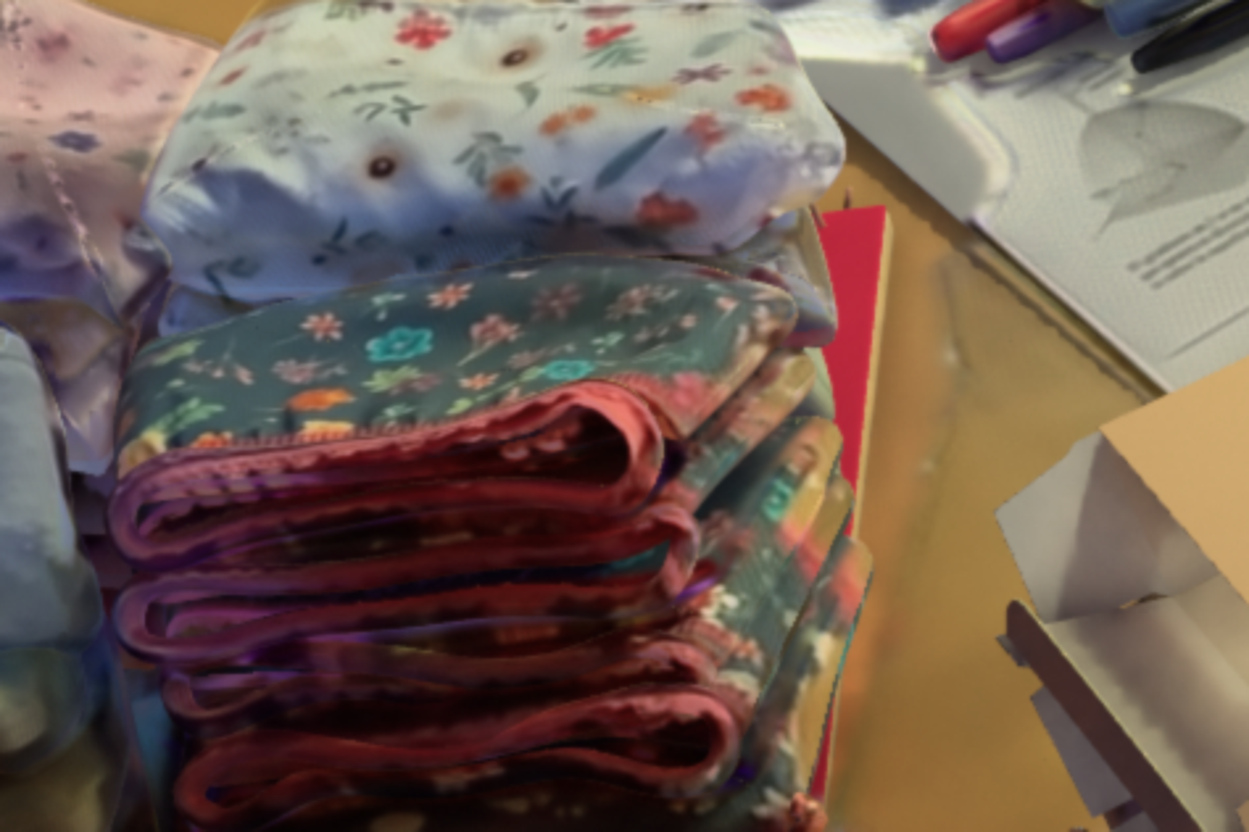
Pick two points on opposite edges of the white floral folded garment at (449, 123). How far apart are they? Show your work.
Physical size ≈ 13.2 cm
Edges: (158, 153), (810, 86)
Size in the image = sqrt((810 - 158)^2 + (153 - 86)^2) = 655 px
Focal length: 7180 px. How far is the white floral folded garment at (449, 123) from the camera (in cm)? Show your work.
Depth = focal length * physical size / size in the image = 7180 * 13.2 / 655 = 144.7 cm
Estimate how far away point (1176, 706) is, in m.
1.25
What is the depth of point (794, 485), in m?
1.39
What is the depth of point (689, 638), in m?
1.36
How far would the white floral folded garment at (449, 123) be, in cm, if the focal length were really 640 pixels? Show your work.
Depth = focal length * physical size / size in the image = 640 * 13.2 / 655 = 12.9 cm
